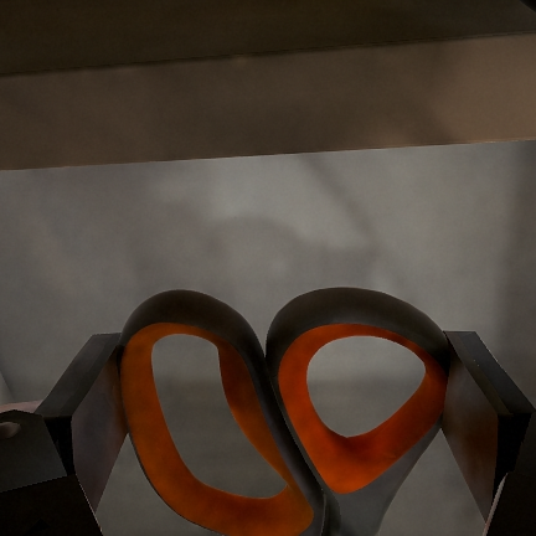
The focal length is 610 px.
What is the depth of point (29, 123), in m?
0.109
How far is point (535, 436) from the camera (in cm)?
8.5
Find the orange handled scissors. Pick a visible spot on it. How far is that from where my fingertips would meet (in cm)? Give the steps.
Where the fingertips would meet: pixel (283, 362), depth ≈ 14.2 cm
Orange handled scissors: pixel (283, 419), depth ≈ 13.6 cm
Ahead = object depth - fingertip depth = 13.6 - 14.2 = -0.6 cm
Right of the fingertips ≈ 0.0 cm
Down from the fingertips ≈ 1.2 cm
Straight-line distance = √(ahead² + right² + down²) = √((-0.6)² + 0.0² + 1.2²) = 1.3 cm
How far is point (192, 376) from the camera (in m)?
0.278
